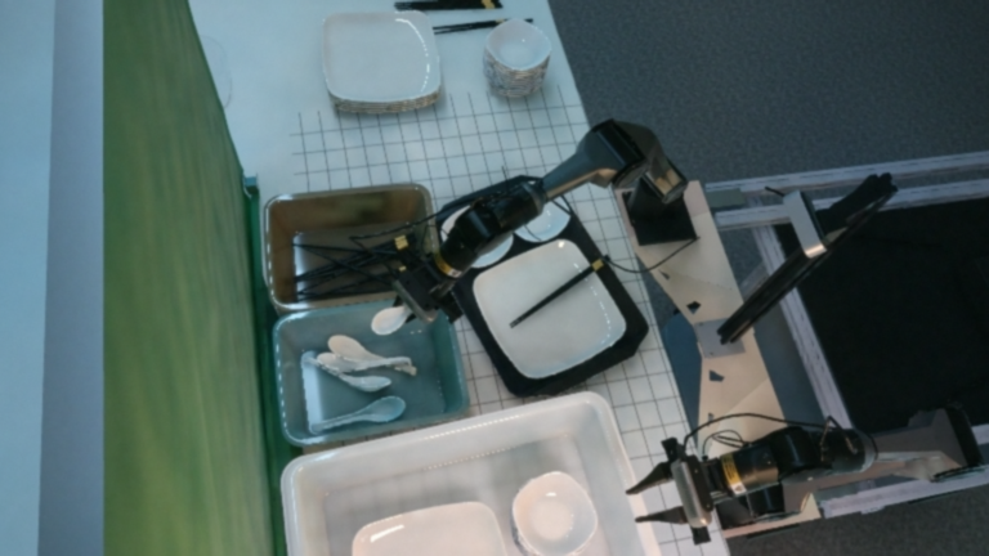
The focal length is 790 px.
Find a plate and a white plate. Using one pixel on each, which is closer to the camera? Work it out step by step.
Plate: at (359, 41), depth ≈ 167.6 cm
White plate: at (553, 326), depth ≈ 147.2 cm
Depths: 147.2 < 167.6
Closer: white plate
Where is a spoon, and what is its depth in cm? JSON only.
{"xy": [392, 322], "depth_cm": 130.1}
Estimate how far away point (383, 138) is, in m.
1.62
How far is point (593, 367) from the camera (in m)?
1.42
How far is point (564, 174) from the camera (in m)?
1.20
